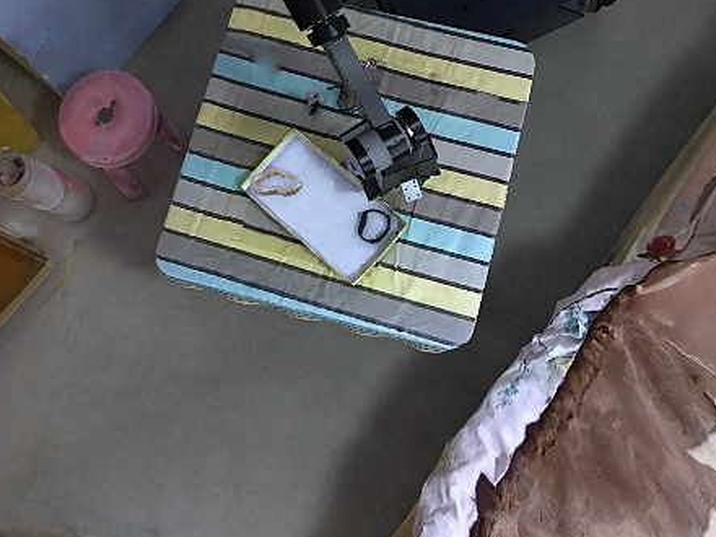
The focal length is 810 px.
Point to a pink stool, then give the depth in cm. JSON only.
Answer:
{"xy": [108, 93], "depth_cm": 187.3}

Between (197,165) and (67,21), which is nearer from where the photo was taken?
(197,165)

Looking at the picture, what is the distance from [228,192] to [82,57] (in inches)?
28.39

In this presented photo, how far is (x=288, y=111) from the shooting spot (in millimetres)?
1557

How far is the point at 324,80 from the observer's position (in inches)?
61.76

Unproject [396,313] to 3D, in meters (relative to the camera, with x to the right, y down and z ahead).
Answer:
(0.069, 0.081, 1.476)

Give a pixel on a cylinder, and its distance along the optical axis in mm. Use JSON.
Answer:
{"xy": [0, 173], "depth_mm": 1839}

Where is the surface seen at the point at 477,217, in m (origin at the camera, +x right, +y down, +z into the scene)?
(0.221, -0.095, 1.502)

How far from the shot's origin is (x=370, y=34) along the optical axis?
1.581 metres

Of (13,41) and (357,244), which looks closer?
(357,244)

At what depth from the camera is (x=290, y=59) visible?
1.580 metres

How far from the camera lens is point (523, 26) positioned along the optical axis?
1968 mm

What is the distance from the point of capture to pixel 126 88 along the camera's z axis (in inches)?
73.77

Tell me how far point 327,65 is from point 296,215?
305mm

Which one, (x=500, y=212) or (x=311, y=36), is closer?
(x=311, y=36)

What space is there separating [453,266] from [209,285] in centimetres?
45.2

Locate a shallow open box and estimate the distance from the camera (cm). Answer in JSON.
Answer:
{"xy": [323, 209], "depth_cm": 151.8}

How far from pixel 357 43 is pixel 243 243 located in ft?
1.480

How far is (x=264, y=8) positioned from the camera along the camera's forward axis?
1602mm

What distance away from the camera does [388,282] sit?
1.488 metres
